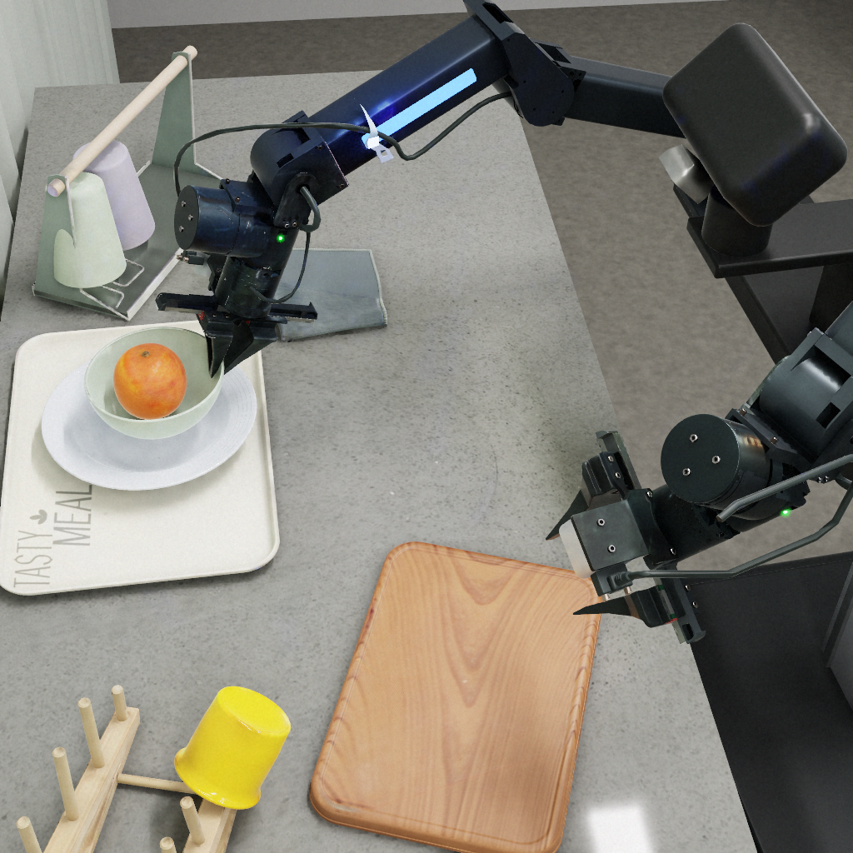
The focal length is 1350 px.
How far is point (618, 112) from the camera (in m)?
1.356
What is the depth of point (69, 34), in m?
2.471
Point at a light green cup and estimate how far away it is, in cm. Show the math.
Pixel: (94, 258)
Edges: (90, 173), (90, 287)
Size in pixels = 287 - 173 = 114 px
Actual size ≈ 13.1 cm
Distance = focal length * actual size / size in pixels = 1350 * 13.1 / 114 = 155.1 cm
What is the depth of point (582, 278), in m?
2.956
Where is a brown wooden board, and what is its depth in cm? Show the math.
Pixel: (409, 727)
Edges: (344, 678), (582, 723)
Size in pixels = sqrt((582 - 344)^2 + (723 - 678)^2) = 242 px
Actual size ≈ 21.5 cm
Distance = focal length * actual size / size in pixels = 1350 * 21.5 / 242 = 119.9 cm
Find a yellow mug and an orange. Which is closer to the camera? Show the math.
Yellow mug: at (235, 775), depth ≈ 106.8 cm
Orange: at (149, 385), depth ≈ 135.1 cm
Compare the depths: 106.8 < 135.1
Answer: yellow mug
